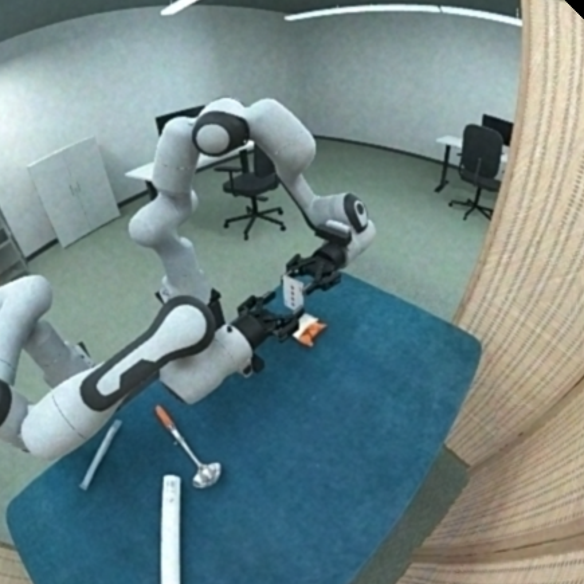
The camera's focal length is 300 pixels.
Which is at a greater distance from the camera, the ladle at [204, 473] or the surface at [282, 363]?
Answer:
the surface at [282, 363]
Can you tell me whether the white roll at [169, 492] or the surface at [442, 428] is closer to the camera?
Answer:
the white roll at [169, 492]
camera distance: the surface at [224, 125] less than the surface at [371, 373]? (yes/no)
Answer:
yes
